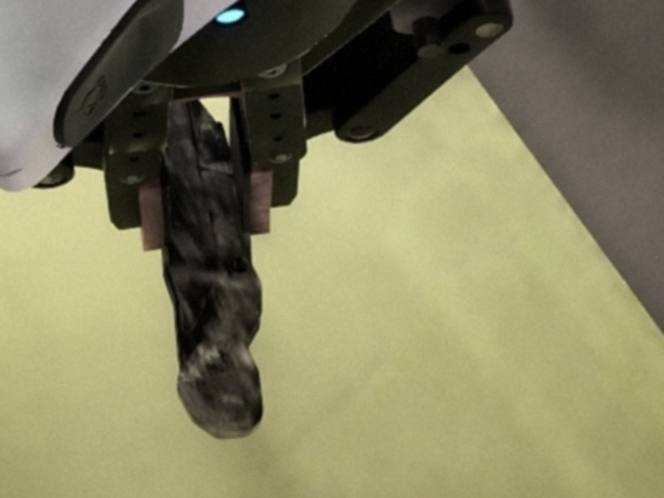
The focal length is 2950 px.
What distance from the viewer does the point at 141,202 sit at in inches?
25.56

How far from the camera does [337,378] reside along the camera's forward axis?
2.483ft

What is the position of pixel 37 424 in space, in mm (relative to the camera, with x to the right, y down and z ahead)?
(-75, 45, 751)

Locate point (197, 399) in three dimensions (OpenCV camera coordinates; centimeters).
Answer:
(-3.0, 3.4, 66.2)

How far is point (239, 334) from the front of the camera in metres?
0.67

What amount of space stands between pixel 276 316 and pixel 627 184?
0.324ft

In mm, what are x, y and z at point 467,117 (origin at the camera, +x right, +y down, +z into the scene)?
(35, -34, 774)

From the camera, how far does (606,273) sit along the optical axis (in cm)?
76.6

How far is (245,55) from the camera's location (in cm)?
54.0

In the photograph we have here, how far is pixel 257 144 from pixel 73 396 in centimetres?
14.4

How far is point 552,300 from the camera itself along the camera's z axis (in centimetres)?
76.4

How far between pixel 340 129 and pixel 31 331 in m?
0.15

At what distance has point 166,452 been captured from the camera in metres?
0.75

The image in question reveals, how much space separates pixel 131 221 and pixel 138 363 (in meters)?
0.10

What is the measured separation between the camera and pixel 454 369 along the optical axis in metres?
0.76

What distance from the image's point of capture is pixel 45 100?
1.525 ft

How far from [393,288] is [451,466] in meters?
0.05
